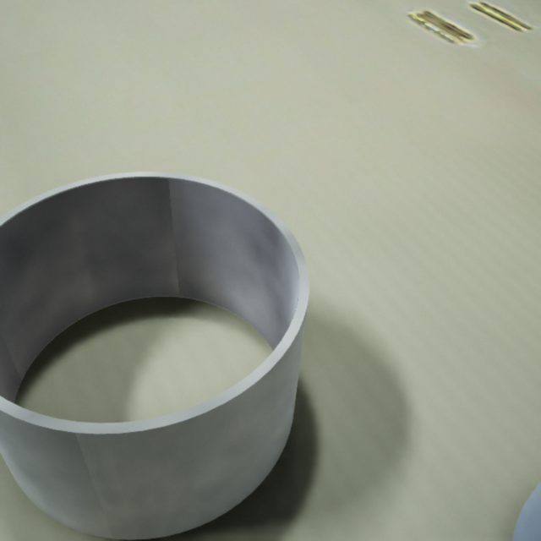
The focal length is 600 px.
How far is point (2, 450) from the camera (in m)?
0.130
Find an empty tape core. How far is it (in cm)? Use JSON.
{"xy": [111, 259], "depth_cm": 17.9}
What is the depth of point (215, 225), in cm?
17.0
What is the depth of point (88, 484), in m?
0.121
